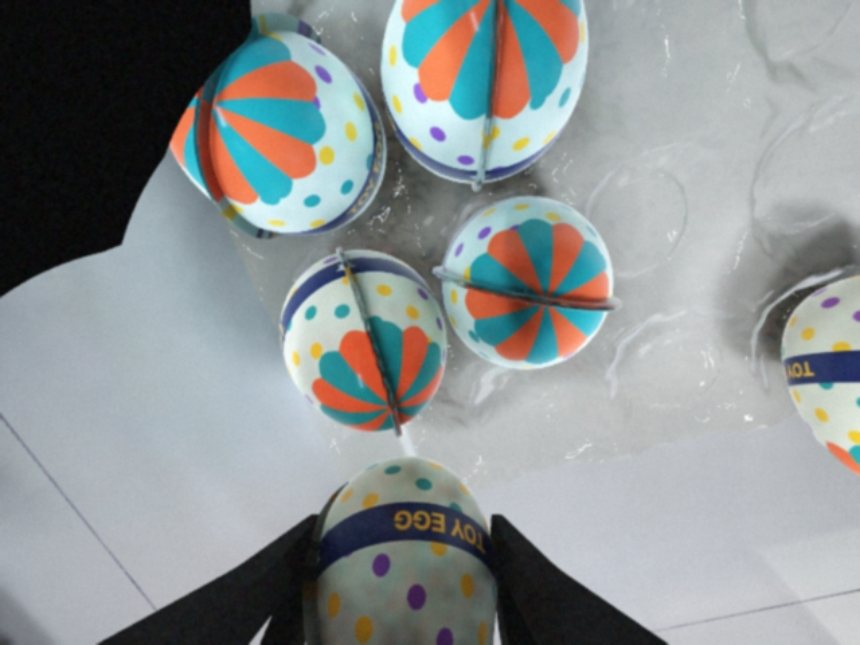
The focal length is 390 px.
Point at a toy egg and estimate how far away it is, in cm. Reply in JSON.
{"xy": [378, 360], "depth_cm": 8.7}
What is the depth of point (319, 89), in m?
0.078
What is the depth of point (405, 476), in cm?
10.2
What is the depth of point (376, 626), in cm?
7.6
